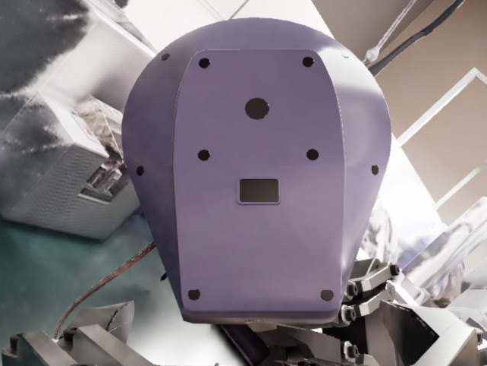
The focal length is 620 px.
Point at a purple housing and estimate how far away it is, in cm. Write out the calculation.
Location: (280, 141)
Opposite edges: (126, 167), (361, 240)
Size in the image = √((361 - 126)² + (240 - 167)²) = 246 px
Physical size ≈ 9.9 cm
Distance from the camera = focal length × physical size / size in the image = 620 × 9.9 / 246 = 25.0 cm
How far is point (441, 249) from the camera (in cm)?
193.8
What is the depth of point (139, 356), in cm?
13.1
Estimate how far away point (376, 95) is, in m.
0.26
